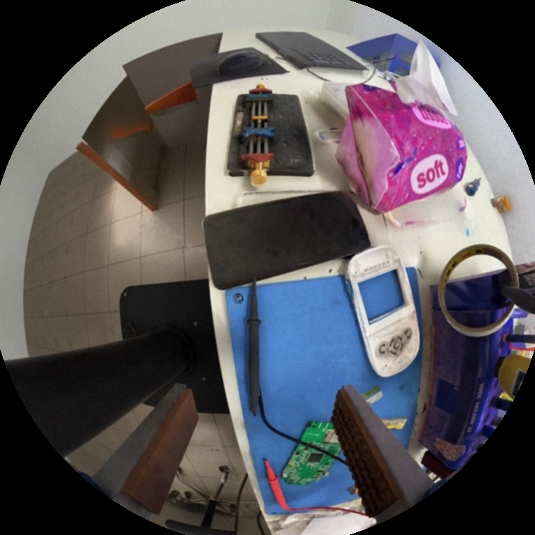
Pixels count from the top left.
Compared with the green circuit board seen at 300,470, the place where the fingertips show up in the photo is higher.
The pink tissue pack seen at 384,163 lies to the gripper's right.
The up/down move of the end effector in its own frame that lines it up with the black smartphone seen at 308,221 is 9.7 cm up.
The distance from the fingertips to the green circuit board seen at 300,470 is 17.9 cm.
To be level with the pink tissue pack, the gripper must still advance 6.9 cm.
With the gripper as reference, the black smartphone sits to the right.
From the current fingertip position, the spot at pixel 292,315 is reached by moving 2.4 cm to the right, 1.5 cm up and 9.1 cm forward.
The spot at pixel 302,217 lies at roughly 17.0 cm from the camera.
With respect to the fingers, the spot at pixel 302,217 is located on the right.
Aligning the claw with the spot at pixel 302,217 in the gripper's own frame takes 3.4 cm to the right and 10.1 cm up.
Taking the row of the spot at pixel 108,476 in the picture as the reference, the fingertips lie above it.
